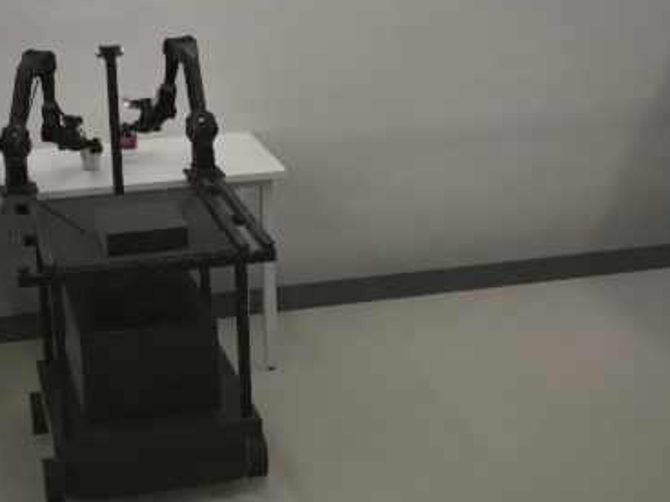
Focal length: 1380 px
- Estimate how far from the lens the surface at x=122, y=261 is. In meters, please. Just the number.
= 3.79
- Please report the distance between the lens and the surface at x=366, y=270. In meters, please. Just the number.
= 5.57
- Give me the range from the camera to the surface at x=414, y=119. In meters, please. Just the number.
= 5.43
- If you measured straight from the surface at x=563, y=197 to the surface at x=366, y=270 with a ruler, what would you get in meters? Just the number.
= 0.88
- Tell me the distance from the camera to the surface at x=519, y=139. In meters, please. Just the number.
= 5.58
